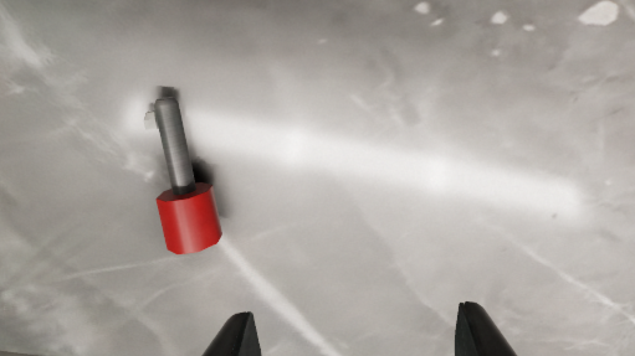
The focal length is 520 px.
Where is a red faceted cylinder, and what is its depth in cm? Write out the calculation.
Pixel: (182, 225)
Edges: (165, 97), (196, 251)
Size in pixels = sqrt((196 - 165)^2 + (251 - 97)^2) = 157 px
Actual size: about 5.4 cm
Distance = focal length * actual size / size in pixels = 520 * 5.4 / 157 = 17.9 cm
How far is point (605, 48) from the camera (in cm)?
18.8
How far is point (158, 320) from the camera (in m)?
0.21
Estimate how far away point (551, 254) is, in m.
0.22
